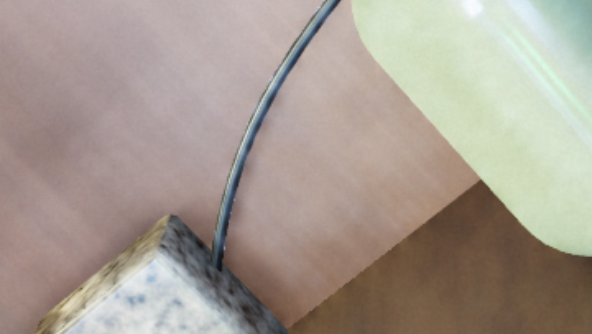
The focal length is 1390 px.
<question>Using depth, how far is the pale green ornament at (x=530, y=27) from pixel (x=189, y=198)?</question>
<answer>~20.7 centimetres</answer>
<question>Am I right that pixel (x=372, y=86) is closer to the camera than the pale green ornament at (x=530, y=27), or not?</question>
<answer>No</answer>
<question>What's the range from the camera to pixel (x=10, y=163)?</question>
<answer>~47.6 centimetres</answer>
<question>Range to pixel (x=254, y=139)?</question>
<answer>~45.8 centimetres</answer>
<question>Pixel (x=443, y=111) or pixel (x=120, y=89): which one is farther away from the camera?</question>
<answer>Pixel (x=120, y=89)</answer>
<question>Pixel (x=189, y=198) is how far from the camera?</question>
<answer>~47.5 centimetres</answer>
<question>Measure pixel (x=10, y=163) to pixel (x=333, y=124), straight line.</question>
<answer>~11.1 centimetres</answer>
<question>How far into the scene is pixel (x=333, y=124), counting from the camera?</question>
<answer>~46.2 centimetres</answer>
